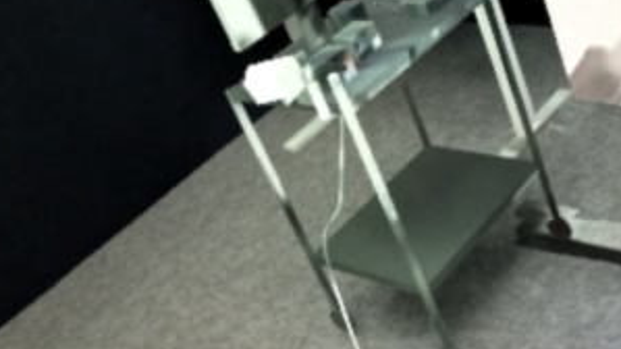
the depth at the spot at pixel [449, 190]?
Judging by eye, the spot at pixel [449, 190] is 2.60 meters from the camera.

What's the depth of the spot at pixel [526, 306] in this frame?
The spot at pixel [526, 306] has a depth from the camera of 2.51 meters.

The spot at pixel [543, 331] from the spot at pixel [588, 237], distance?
The straight-line distance between the spot at pixel [543, 331] and the spot at pixel [588, 237] is 0.37 meters.

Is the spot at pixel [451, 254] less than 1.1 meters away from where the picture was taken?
no

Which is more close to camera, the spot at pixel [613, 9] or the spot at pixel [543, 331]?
Comparing the spot at pixel [613, 9] and the spot at pixel [543, 331], the smaller distance from the camera belongs to the spot at pixel [543, 331].

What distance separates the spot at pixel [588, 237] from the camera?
From the lens, the spot at pixel [588, 237] is about 2.63 meters away.

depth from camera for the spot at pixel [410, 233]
The spot at pixel [410, 233] lies at roughly 2.50 meters from the camera.

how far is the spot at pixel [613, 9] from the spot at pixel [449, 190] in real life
As the crow flies, the spot at pixel [449, 190] to the spot at pixel [613, 9] is 0.86 meters.

